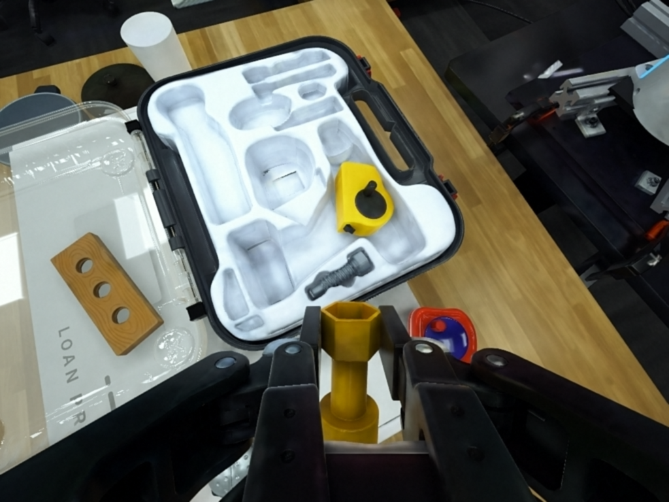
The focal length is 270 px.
how far away is the spot at pixel (134, 27) from the camera in this shot
Report lengths in centimeters.
Answer: 39.6
Find the real distance, not the image one, between the white round container seen at (150, 46) and the brown wooden block seen at (114, 302). Report lengths in centimeters.
Answer: 38.5
farther from camera: the brown wooden block seen at (114, 302) than the white round container seen at (150, 46)?
Answer: No.
Hey, which is nearer the camera, the spot at pixel (234, 38) or the yellow toy tape measure seen at (361, 199)?
Answer: yellow toy tape measure seen at (361, 199)
